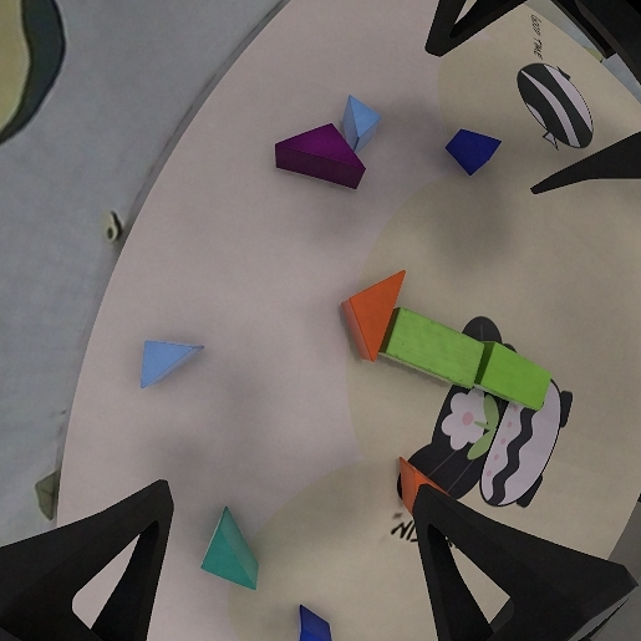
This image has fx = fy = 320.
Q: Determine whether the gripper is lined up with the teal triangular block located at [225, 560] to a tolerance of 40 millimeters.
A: No
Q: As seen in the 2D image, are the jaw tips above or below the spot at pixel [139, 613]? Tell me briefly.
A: The jaw tips appear above the spot at pixel [139, 613] in the 2D image.
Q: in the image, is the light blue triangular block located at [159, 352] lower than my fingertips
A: No.
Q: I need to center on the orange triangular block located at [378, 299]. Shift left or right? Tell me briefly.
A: From what I can see, right.
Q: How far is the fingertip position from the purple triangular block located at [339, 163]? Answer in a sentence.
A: It measures 174 millimeters.
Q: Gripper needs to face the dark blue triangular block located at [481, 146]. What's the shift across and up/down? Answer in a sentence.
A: The move is 129 millimeters right and 160 millimeters up.
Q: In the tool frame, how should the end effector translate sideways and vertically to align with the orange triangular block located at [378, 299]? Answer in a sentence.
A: The sideways and vertical offset from the gripper's axis to the orange triangular block located at [378, 299] is 46 millimeters right and 53 millimeters up.
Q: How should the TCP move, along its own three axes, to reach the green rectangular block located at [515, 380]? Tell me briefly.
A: Approximately 140 millimeters right, 7 millimeters up and 76 millimeters forward.
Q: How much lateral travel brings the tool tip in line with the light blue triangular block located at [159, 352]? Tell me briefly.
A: Should be 72 millimeters left.
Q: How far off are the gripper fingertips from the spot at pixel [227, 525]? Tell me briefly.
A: My estimate: 106 millimeters.
